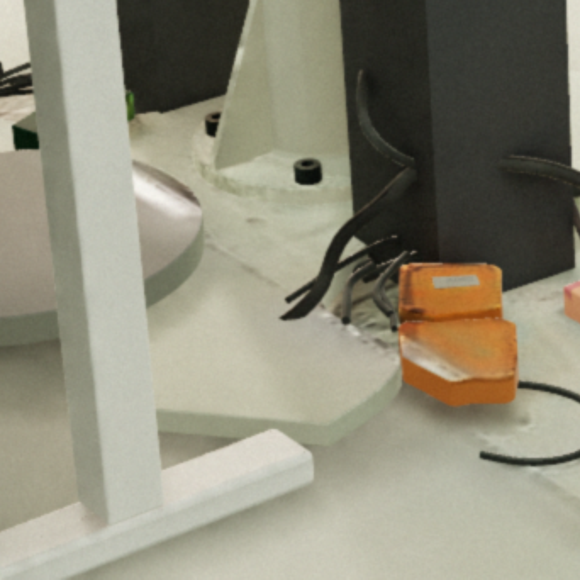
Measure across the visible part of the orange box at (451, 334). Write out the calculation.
Physical size ≈ 9.7 cm
Opposite edges: (398, 334), (516, 334)
Size in the image = 516 - 398 = 118 px
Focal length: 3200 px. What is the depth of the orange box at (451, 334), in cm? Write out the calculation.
Depth = focal length · physical size / size in the image = 3200 · 9.7 / 118 = 263.1 cm
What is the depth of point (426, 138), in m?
2.694
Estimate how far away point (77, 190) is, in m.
2.296
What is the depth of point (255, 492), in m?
2.475
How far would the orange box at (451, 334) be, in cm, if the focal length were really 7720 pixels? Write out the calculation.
Depth = focal length · physical size / size in the image = 7720 · 9.7 / 118 = 634.6 cm
